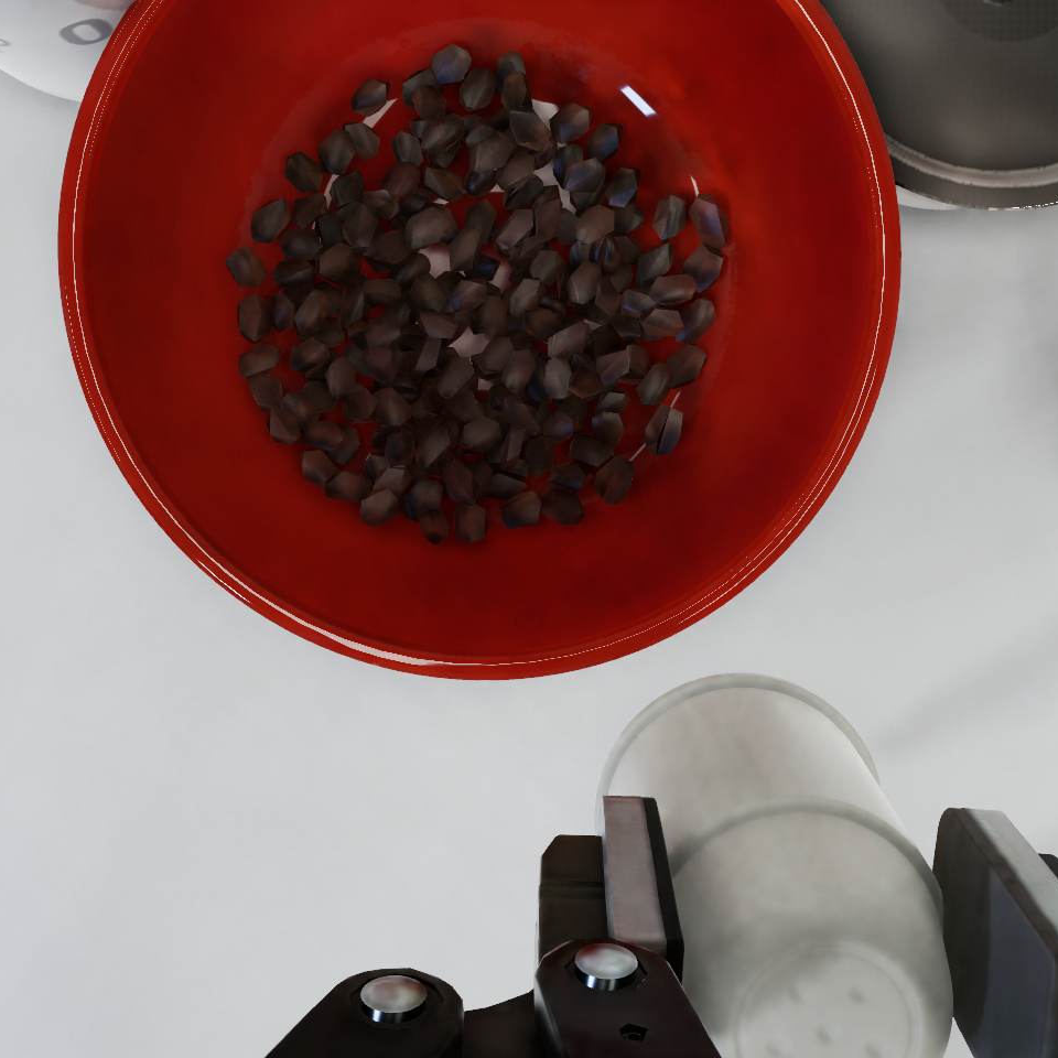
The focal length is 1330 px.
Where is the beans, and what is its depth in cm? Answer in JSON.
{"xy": [302, 306], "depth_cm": 29.6}
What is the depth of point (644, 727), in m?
0.205
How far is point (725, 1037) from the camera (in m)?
0.139
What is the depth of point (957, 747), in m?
0.323
